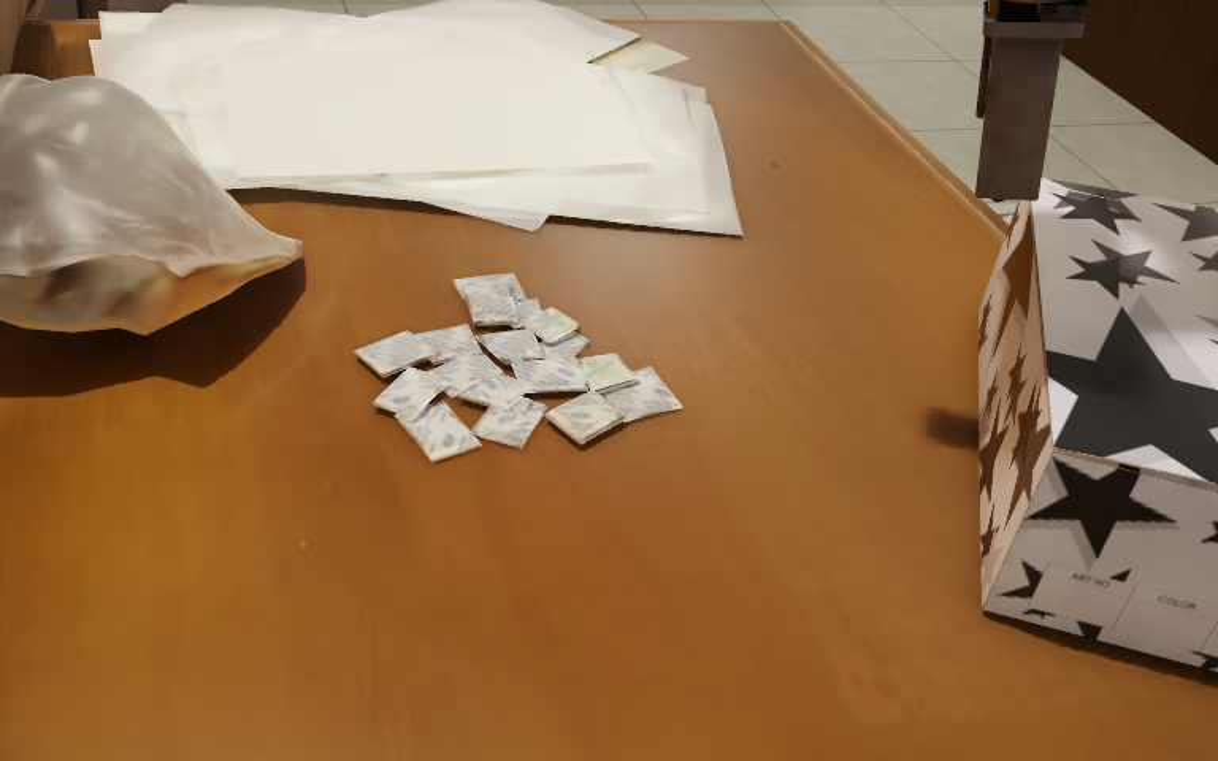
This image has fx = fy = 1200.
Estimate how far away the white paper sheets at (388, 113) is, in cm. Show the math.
Actual size ≈ 28.7 cm
Edges: (228, 117), (616, 109)
Size in the image = √((616 - 228)² + (117 - 109)²) = 388 px
Depth = focal length × actual size / size in the image = 1200 × 28.7 / 388 = 88.8 cm
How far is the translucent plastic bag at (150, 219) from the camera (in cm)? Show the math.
Actual size ≈ 12.5 cm
Edges: (150, 104), (150, 332)
Size in the image = 332 - 104 = 228 px
Depth = focal length × actual size / size in the image = 1200 × 12.5 / 228 = 65.8 cm
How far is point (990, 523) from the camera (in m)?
0.59
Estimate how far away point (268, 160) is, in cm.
79.5
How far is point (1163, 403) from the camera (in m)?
0.54
